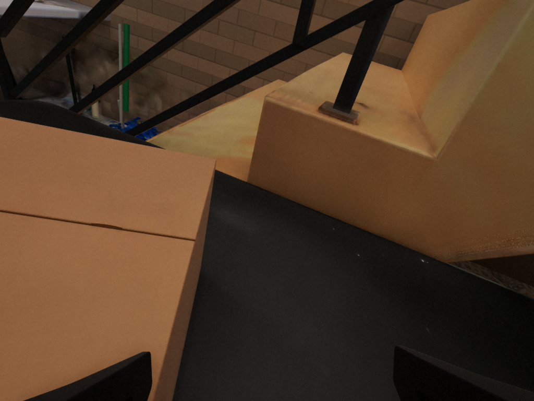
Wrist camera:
The side of the gripper that pixel (365, 329) is on is the right.
The fingertips will meet pixel (51, 167) after a gripper-frame move of 16.9 centimetres left, 7.3 centimetres up and 12.3 centimetres forward.
Pixel (365, 329) sits 37.8 centimetres from the camera.
The side-to-side move that centers the gripper on pixel (123, 158) is 12.9 centimetres left.
The approach depth from the fingertips to pixel (123, 158) is about 15.7 centimetres.
Viewed through the wrist-mounted camera, pixel (123, 158) is displaced vertically from the gripper's boresight by 8.1 centimetres up.
